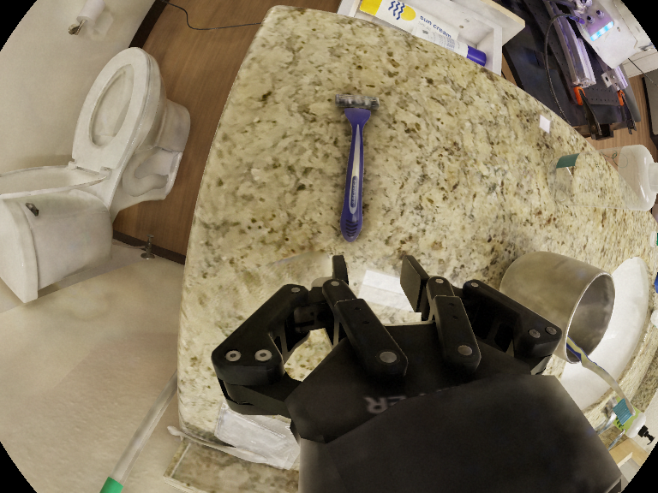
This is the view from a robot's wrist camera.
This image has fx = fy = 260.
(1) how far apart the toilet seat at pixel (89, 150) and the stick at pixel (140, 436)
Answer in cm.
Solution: roughly 89.3 cm
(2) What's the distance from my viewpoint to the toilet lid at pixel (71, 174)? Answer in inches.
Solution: 20.7 in.
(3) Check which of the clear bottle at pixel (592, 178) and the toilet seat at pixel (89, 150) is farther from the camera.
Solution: It would be the toilet seat.
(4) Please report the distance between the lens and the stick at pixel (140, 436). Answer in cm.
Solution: The camera is 18.3 cm from the stick at pixel (140, 436).
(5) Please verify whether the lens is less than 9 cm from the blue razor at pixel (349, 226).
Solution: No.
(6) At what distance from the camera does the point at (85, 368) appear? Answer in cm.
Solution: 29.1 cm or so.
